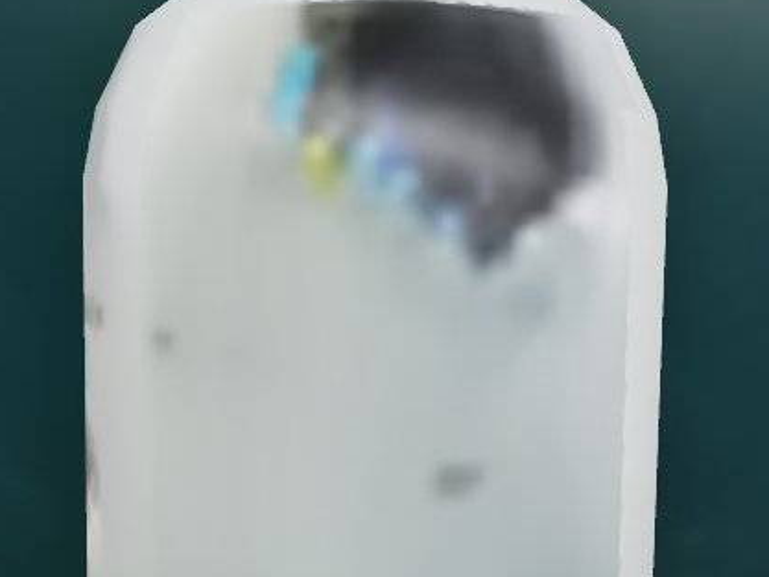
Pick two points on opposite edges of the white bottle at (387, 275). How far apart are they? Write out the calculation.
Real size ≈ 4.2 cm
Edges: (85, 275), (663, 275)
Apparent size = 663 − 85 = 578 px
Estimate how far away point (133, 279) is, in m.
0.070
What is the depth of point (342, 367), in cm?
6.4
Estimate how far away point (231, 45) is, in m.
0.067
